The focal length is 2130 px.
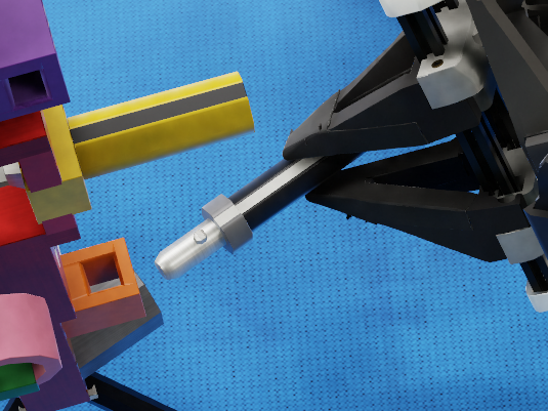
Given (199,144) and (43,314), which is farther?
(199,144)

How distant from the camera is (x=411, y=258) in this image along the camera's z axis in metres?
0.891

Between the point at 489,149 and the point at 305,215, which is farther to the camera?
the point at 305,215

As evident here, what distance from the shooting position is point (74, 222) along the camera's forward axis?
2.141 ft

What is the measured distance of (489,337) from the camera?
876 millimetres

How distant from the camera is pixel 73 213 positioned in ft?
2.120

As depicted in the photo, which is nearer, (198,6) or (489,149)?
(489,149)

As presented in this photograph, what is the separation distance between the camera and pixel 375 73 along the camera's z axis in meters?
0.788

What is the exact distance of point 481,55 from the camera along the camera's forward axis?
748mm

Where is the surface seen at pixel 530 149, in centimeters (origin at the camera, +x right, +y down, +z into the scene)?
(8.8, -1.9, 73.4)

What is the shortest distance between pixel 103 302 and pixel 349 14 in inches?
9.89

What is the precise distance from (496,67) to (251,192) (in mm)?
119

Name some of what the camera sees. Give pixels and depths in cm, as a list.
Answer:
- rod (245, 212): 79.9 cm

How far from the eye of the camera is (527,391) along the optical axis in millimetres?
867

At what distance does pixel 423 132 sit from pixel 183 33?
0.688 feet

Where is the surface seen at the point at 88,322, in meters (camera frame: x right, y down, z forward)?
(-0.065, 0.041, 0.745)

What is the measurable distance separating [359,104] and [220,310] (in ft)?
0.489

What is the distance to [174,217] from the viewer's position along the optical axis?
90.2 cm
